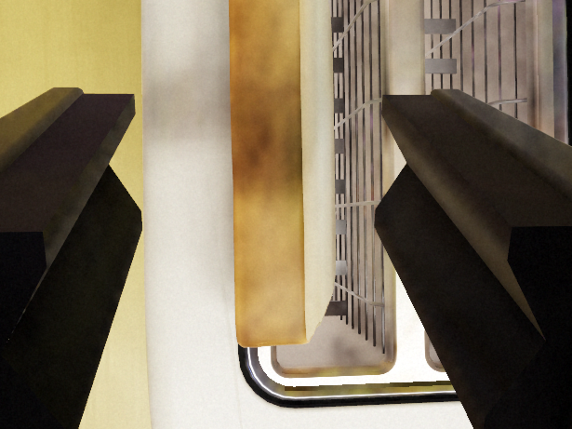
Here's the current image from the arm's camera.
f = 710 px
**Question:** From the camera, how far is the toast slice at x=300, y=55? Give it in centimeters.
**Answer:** 14 centimeters.

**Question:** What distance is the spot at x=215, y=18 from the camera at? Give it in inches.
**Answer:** 7 inches.

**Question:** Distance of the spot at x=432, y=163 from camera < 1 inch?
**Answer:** No.

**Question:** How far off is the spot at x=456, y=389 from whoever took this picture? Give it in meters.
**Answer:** 0.07 meters.

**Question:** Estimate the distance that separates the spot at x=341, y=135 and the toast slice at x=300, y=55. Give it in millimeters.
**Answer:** 124 millimeters.

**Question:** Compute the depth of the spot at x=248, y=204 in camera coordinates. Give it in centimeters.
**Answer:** 14 centimeters.

